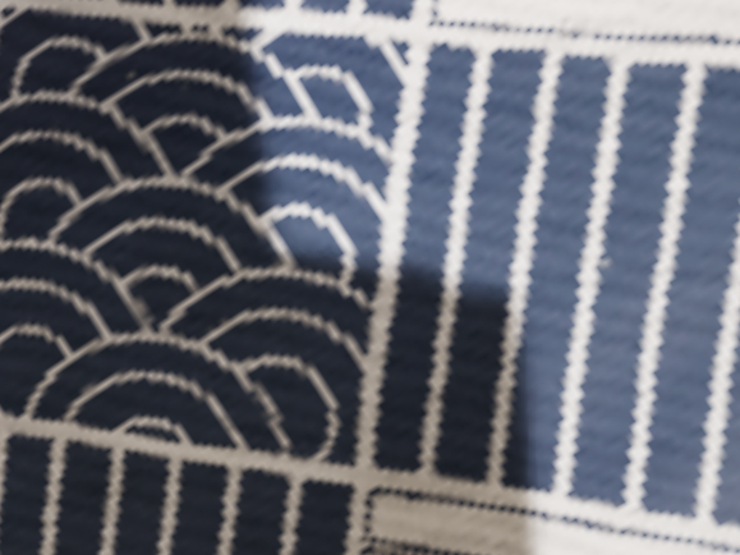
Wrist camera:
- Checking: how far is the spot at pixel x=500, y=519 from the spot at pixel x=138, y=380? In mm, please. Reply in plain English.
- Best guess: 66 millimeters.
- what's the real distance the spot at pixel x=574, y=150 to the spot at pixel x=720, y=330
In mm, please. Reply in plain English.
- That's roughly 36 millimeters.
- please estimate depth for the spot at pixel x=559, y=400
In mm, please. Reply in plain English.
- Maybe 141 millimeters.
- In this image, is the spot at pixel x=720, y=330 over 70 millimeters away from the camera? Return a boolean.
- True
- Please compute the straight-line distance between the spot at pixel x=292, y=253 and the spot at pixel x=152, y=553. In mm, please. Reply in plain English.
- Best guess: 60 millimeters.
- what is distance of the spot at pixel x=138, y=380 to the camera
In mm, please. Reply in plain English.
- I'd say 150 millimeters.
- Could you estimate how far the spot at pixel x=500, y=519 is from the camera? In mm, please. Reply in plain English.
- The spot at pixel x=500, y=519 sits about 144 millimeters away.
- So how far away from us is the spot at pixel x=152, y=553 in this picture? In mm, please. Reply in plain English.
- Estimated at 155 millimeters.
